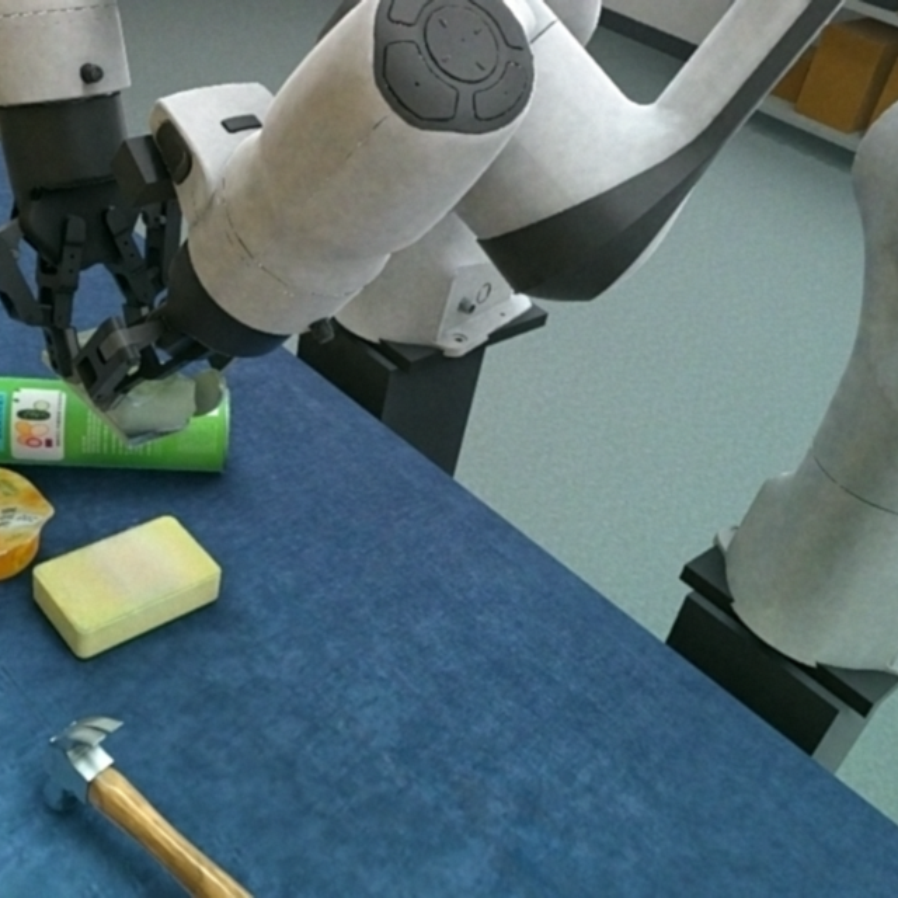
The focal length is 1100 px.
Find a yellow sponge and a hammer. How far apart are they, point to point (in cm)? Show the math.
Yellow sponge: at (91, 592), depth ≈ 74.3 cm
Hammer: at (128, 810), depth ≈ 59.4 cm
Gap in the image plane ≈ 11.3 cm
Depth gap = 74.3 - 59.4 = 14.9 cm
Straight-line distance = sqrt(gap in the image plane^2 + depth gap^2) = sqrt(11.3^2 + 14.9^2) = 18.7 cm
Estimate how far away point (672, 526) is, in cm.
215.3
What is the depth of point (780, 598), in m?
0.823
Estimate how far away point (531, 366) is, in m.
2.547
